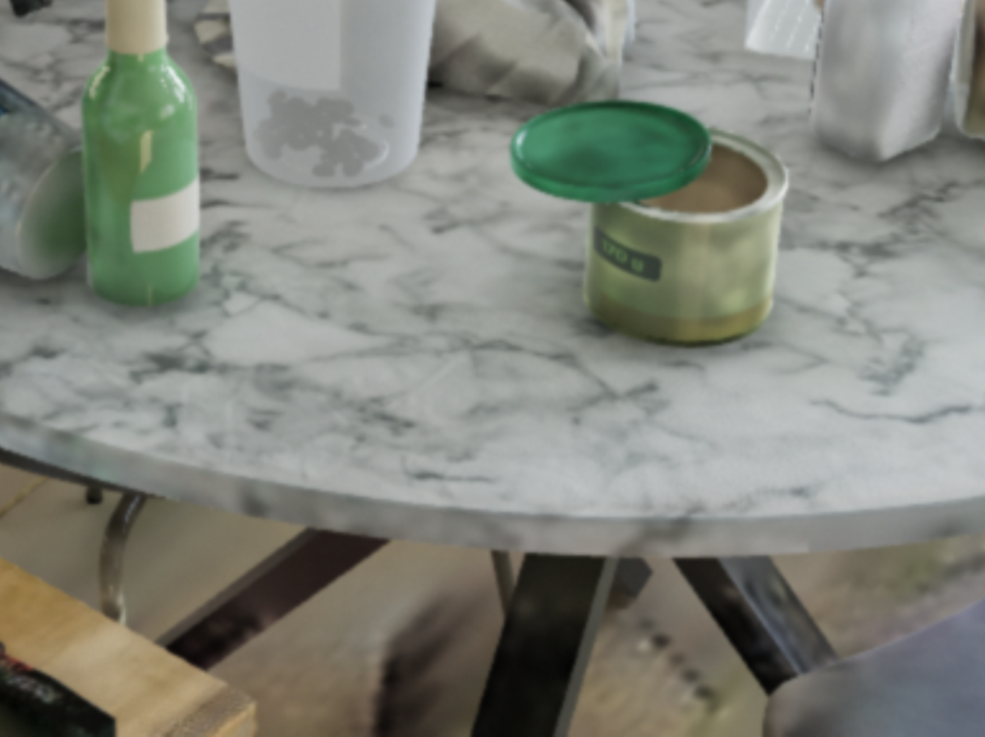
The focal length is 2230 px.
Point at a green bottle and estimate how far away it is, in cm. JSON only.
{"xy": [124, 198], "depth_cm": 94.0}
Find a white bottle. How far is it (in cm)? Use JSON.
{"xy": [889, 72], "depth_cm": 106.0}
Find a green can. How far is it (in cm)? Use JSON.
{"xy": [681, 254], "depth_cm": 92.3}
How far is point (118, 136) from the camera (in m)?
0.926
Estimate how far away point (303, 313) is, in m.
0.965
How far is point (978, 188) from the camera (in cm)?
107.0
